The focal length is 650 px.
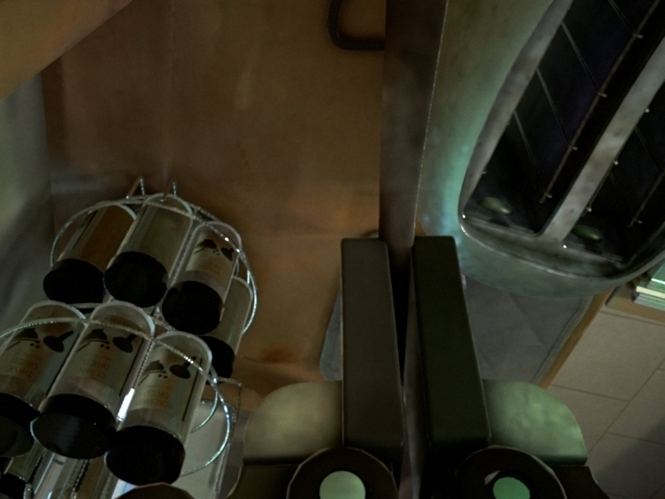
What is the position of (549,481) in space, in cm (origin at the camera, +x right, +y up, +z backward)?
(2.3, -2.4, -6.7)

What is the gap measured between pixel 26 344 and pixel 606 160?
0.340 meters

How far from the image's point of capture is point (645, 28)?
0.264m

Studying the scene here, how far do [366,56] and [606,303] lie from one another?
1.502ft

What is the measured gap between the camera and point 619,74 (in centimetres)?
27.6

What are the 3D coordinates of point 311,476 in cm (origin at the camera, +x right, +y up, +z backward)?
(-0.2, -2.4, -6.8)

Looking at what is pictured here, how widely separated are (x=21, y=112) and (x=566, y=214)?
0.389 meters

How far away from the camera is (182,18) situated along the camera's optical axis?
1.482 ft

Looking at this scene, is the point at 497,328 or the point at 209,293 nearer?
the point at 209,293

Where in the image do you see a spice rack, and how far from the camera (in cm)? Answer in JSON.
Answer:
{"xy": [230, 437], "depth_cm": 46.6}

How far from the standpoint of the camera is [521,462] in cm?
6.9

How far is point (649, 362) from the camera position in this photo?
1850mm

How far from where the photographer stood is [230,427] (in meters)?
0.452

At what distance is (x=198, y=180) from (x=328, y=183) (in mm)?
109

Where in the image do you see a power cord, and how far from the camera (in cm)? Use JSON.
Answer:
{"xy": [334, 19], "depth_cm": 43.4}

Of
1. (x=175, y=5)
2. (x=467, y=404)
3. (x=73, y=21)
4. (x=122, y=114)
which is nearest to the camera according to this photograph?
(x=467, y=404)

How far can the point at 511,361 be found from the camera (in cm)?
61.3

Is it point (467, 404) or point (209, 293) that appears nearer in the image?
point (467, 404)

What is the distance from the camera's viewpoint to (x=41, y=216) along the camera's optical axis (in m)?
0.555
